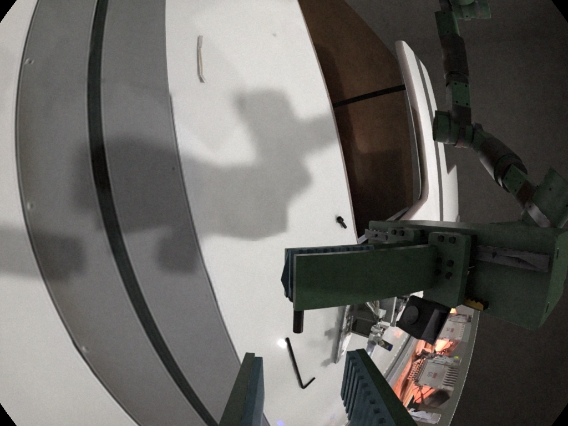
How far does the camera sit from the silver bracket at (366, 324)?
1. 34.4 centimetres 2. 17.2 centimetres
1
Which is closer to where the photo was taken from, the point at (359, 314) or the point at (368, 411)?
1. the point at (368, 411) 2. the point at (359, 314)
1
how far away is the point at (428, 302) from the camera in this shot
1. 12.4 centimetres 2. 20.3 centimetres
1
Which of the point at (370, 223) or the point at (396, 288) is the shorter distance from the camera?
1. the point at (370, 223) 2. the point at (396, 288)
2
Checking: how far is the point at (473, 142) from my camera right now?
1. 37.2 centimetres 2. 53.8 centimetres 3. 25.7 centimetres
1
